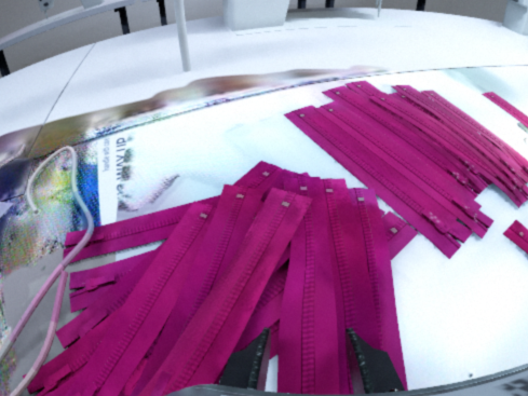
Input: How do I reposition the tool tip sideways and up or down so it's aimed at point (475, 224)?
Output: 14.1 cm to the right, then 4.1 cm up
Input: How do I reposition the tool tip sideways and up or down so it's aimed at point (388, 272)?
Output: 5.4 cm to the right, then 1.9 cm up
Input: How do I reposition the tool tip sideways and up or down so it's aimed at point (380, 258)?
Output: 5.0 cm to the right, then 2.7 cm up
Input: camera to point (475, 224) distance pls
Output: around 21.1 cm
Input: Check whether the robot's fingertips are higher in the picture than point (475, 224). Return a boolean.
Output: false
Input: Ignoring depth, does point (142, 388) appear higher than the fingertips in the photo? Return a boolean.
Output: false
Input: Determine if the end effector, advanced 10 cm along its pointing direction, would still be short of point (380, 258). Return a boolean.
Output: false
